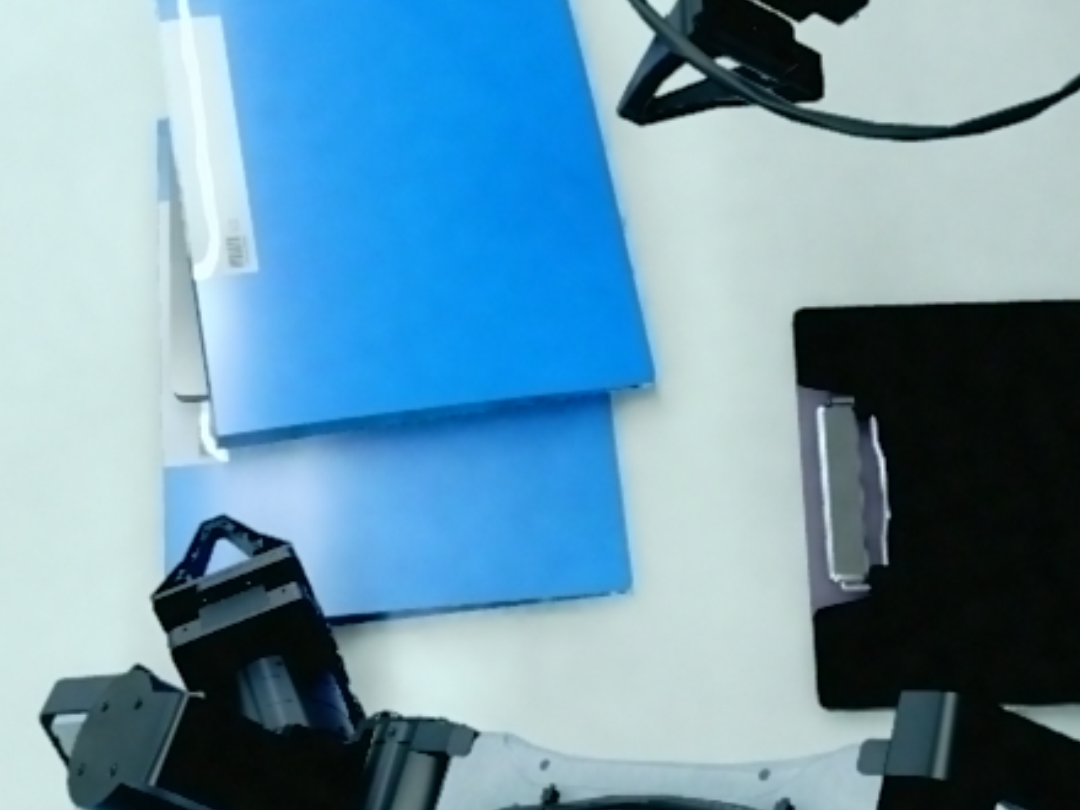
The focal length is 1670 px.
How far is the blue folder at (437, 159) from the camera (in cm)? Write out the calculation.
Real size ≈ 23.1 cm
Edges: (179, 196), (601, 136)
Size in the image = √((601 − 179)² + (196 − 136)²) = 426 px
Depth = focal length × real size ÷ size in the image = 1670 × 23.1 ÷ 426 = 90.6 cm
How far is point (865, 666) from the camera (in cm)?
82.9
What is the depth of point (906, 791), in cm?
48.4
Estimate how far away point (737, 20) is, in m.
0.594
